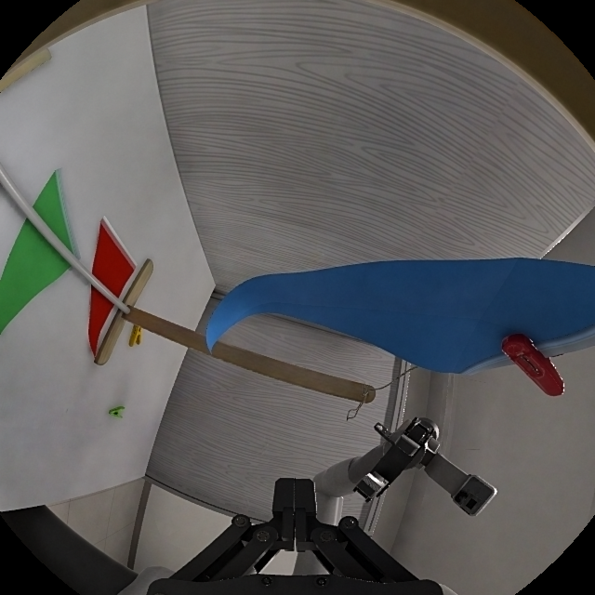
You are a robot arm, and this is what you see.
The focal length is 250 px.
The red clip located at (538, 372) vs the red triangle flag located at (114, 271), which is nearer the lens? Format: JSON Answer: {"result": "red clip"}
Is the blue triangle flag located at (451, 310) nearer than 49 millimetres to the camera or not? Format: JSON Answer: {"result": false}
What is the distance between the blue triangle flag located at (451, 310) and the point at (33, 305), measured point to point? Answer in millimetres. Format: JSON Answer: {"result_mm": 411}
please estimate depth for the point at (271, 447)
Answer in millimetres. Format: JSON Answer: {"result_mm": 705}
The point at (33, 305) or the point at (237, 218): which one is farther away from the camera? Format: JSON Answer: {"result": "point at (237, 218)"}
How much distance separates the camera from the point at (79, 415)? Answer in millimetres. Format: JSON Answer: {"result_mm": 296}
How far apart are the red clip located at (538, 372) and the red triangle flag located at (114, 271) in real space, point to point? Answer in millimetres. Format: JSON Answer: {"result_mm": 512}
